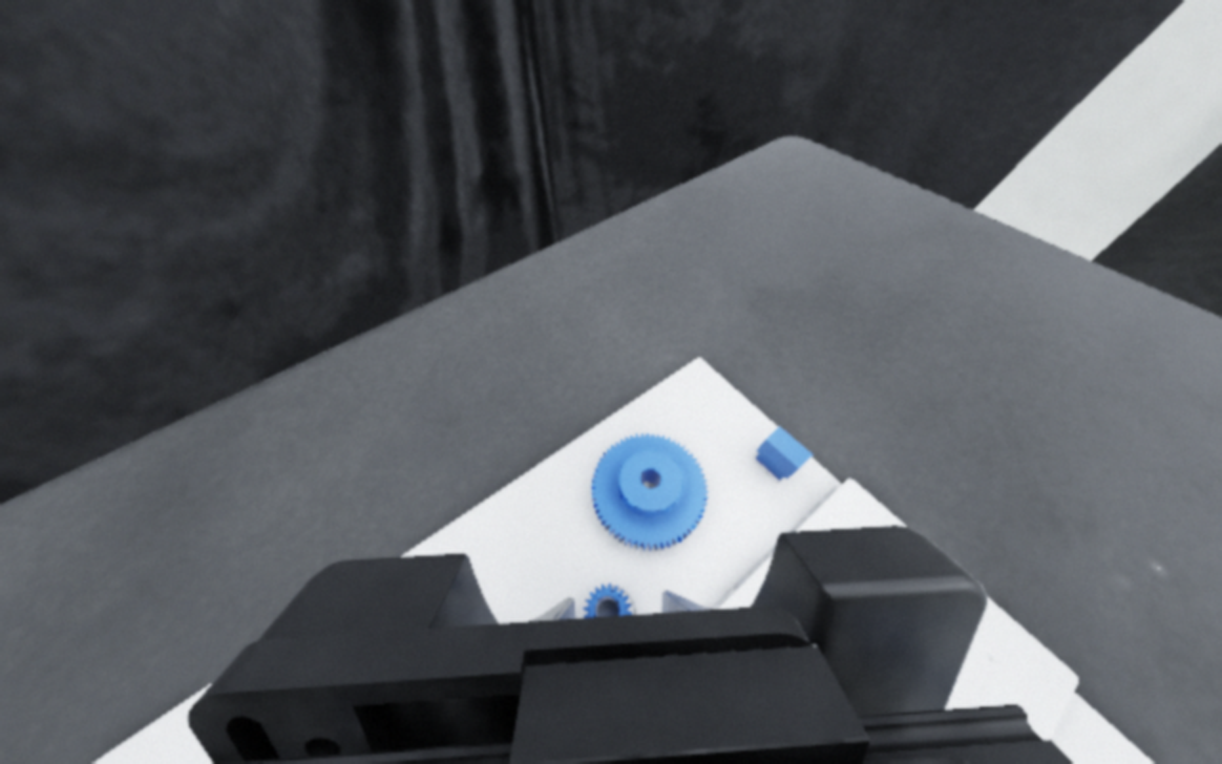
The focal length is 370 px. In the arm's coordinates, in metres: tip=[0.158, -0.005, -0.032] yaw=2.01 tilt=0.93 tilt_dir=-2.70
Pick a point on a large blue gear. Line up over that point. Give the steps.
Large blue gear: pixel (625, 510)
Going straight down, the gripper lands at: (617, 608)
Offset right in the image ≈ 0.007 m
Offset up in the image ≈ 0.042 m
Image right, in the arm's axes = (cos(yaw), sin(yaw)) = (cos(2.01), sin(2.01)) = (-0.425, 0.905)
Image up, in the arm's axes = (-sin(yaw), cos(yaw)) = (-0.905, -0.425)
Move = offset right × image right + offset up × image up = 0.007 × (-0.425, 0.905) + 0.042 × (-0.905, -0.425) = (-0.041, -0.012) m
Target = tip + move = (0.158, -0.005) + (-0.041, -0.012) = (0.117, -0.017) m
Length of the move = √((-0.041)² + (-0.012)²) = 0.043 m
Lined up to begin with (within 0.02 m)? 0.043 ≥ 0.02, so no
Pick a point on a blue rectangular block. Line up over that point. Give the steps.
Blue rectangular block: pixel (787, 461)
Going straight down, the gripper lands at: (617, 608)
Offset right in the image ≈ 0.091 m
Offset up in the image ≈ 0.059 m
Image right, in the arm's axes = (cos(yaw), sin(yaw)) = (cos(2.01), sin(2.01)) = (-0.425, 0.905)
Image up, in the arm's axes = (-sin(yaw), cos(yaw)) = (-0.905, -0.425)
Move = offset right × image right + offset up × image up = 0.091 × (-0.425, 0.905) + 0.059 × (-0.905, -0.425) = (-0.092, 0.057) m
Target = tip + move = (0.158, -0.005) + (-0.092, 0.057) = (0.066, 0.052) m
Length of the move = √((-0.092)² + 0.057²) = 0.108 m
Lined up to begin with (within 0.02 m)? 0.108 ≥ 0.02, so no
